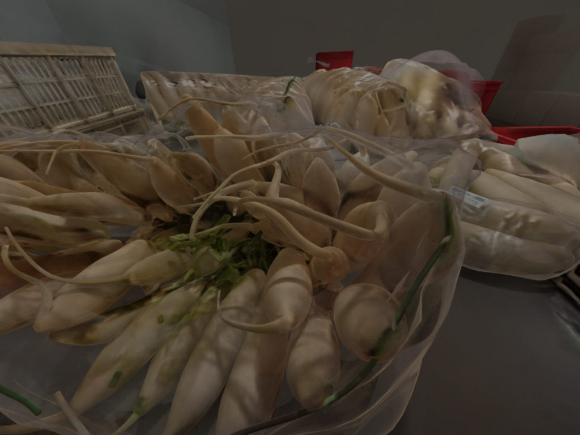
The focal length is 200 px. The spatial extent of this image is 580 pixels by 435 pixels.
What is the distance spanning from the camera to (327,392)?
0.119 meters

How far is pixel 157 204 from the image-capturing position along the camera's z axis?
37.0 cm

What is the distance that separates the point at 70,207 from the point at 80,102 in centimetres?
56.9

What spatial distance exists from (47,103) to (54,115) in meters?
0.032

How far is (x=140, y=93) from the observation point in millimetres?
1189

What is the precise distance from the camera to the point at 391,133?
1.906ft

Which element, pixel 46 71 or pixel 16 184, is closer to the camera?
pixel 16 184

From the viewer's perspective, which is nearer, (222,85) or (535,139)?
(535,139)

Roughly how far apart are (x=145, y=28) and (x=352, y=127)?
1.582m

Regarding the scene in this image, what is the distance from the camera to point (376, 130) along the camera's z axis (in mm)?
570

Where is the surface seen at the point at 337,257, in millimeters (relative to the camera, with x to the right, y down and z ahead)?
(43, 36, 178)

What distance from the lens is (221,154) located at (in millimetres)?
292

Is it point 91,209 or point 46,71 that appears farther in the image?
point 46,71

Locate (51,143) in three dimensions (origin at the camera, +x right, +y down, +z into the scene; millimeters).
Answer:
(-294, -92, 243)

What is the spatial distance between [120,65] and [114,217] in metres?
1.327

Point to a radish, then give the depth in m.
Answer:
(311, 391), 0.112 m

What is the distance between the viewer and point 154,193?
356 millimetres

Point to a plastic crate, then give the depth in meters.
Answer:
(45,51), 0.478 meters

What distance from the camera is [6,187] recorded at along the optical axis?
21.4 cm
